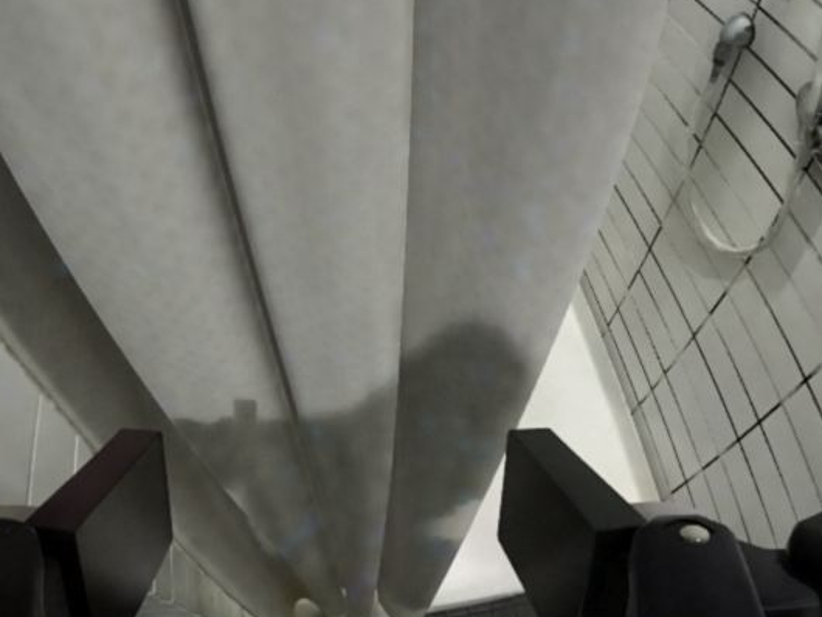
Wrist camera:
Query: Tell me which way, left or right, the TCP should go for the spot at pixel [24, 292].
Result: left
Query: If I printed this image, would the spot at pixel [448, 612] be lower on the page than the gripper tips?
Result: yes
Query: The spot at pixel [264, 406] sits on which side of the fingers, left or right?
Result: left
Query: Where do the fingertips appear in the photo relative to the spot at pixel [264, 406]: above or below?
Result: below
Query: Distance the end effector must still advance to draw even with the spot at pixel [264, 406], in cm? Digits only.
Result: 13.3
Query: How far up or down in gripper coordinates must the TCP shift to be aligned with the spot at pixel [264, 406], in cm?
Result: down by 3.0
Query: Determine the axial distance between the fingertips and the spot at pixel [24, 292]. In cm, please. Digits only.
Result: 10.0
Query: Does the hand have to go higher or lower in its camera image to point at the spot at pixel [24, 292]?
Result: up
